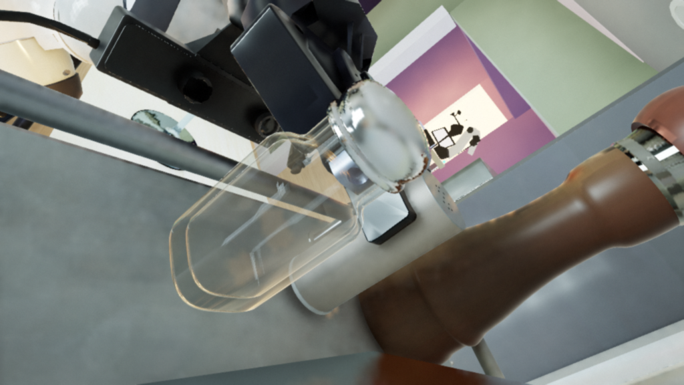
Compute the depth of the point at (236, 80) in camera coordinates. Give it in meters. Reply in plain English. Its depth is about 0.275 m.
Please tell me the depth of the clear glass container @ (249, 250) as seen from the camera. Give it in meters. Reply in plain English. I'd estimate 0.123 m.
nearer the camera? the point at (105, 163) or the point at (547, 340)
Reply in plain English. It looks like the point at (105, 163) is nearer.
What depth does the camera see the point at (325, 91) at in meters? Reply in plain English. Looks like 0.155 m.
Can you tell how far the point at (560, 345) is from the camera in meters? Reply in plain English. The camera is 0.820 m from the point at (560, 345).
